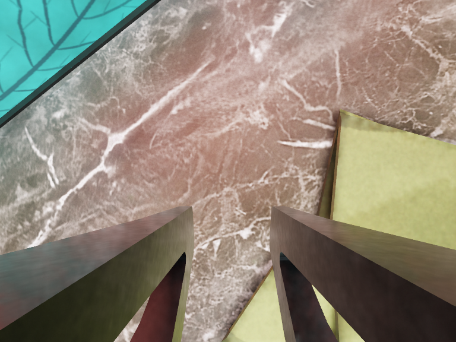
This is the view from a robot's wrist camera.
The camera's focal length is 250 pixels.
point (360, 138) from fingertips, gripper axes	right 8.3 cm, up 1.1 cm and forward 8.3 cm
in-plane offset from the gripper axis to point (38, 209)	left 16.9 cm and down 6.2 cm
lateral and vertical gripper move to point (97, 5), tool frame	left 11.0 cm and up 10.4 cm
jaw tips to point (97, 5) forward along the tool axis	17.0 cm
